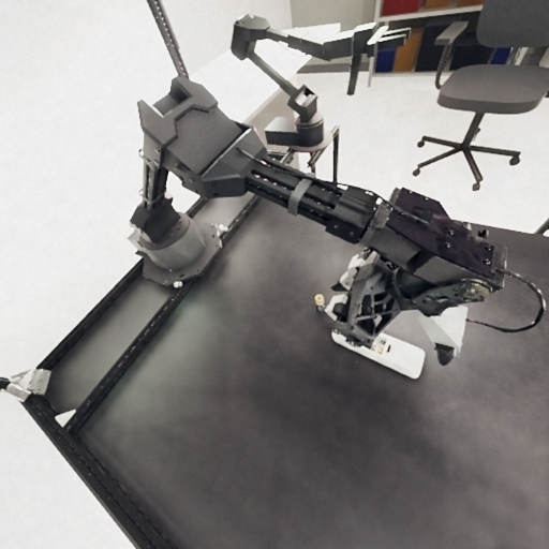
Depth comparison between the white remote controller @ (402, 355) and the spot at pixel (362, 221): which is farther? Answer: The white remote controller @ (402, 355), I'd say.
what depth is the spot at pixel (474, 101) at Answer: Estimated at 125.6 cm.
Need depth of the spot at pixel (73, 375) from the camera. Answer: I'd estimate 50.1 cm.
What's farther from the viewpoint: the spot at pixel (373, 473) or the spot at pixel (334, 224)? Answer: the spot at pixel (373, 473)
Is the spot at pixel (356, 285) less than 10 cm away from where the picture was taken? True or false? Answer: false
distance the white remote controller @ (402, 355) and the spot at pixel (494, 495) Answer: About 18.3 cm apart.
